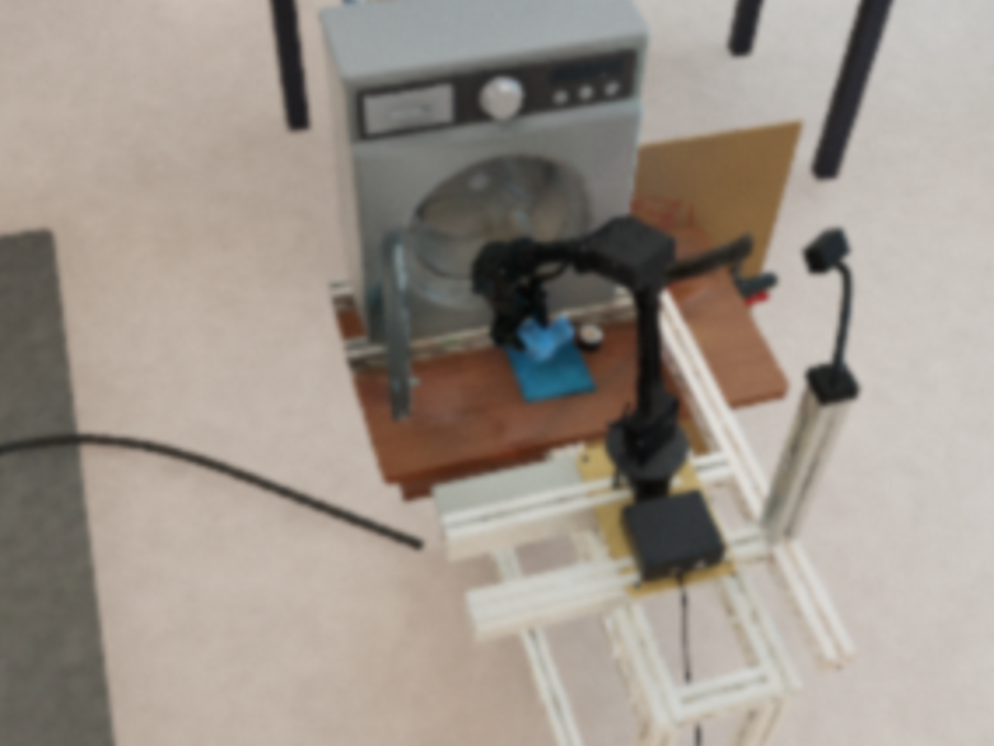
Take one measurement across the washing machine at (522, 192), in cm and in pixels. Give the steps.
Physical size ≈ 38.0 cm
Opposite edges: (339, 216), (633, 179)
Size in the image = √((633 − 339)² + (216 − 179)²) = 296 px
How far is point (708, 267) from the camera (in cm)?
183.5
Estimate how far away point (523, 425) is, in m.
1.684
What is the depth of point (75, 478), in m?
2.474
